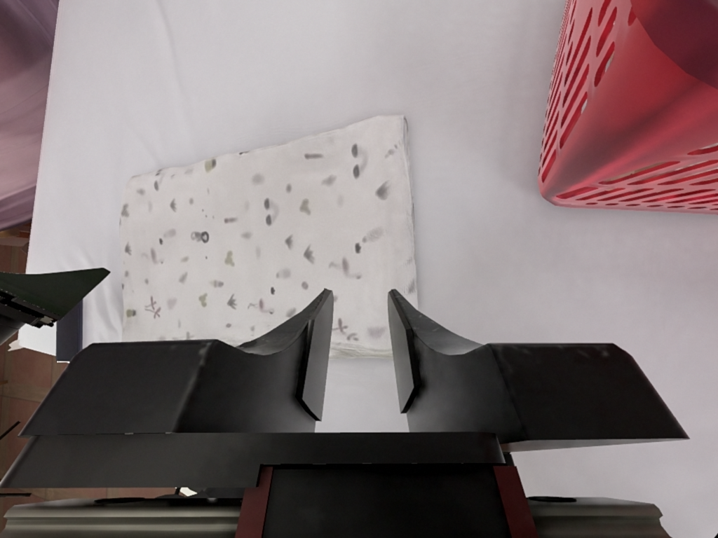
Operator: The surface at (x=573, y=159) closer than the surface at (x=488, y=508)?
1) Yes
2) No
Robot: 2
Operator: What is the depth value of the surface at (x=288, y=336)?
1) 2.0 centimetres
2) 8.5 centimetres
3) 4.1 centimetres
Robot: 2
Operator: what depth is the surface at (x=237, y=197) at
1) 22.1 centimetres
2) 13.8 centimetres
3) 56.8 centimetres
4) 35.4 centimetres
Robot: 4
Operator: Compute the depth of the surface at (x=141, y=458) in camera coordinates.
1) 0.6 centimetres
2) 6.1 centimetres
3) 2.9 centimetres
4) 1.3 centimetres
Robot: 3
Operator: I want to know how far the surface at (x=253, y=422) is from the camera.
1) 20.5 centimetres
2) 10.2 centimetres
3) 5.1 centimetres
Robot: 3
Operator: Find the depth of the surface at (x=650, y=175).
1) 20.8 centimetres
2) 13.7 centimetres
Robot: 2
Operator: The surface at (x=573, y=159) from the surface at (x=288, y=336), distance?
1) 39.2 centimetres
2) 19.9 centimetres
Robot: 2
